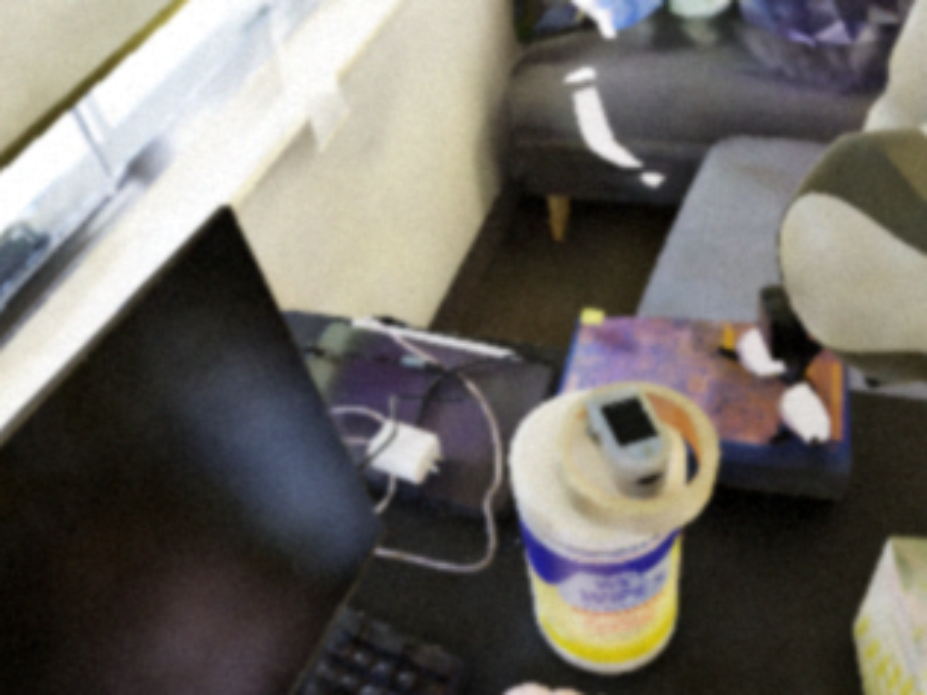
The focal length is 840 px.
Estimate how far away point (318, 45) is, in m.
1.327
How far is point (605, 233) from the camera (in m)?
2.085
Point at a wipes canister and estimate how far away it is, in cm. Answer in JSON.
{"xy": [617, 634], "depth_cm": 58.5}
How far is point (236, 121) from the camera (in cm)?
121.4
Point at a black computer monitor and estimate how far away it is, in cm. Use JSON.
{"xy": [165, 629], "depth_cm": 46.0}
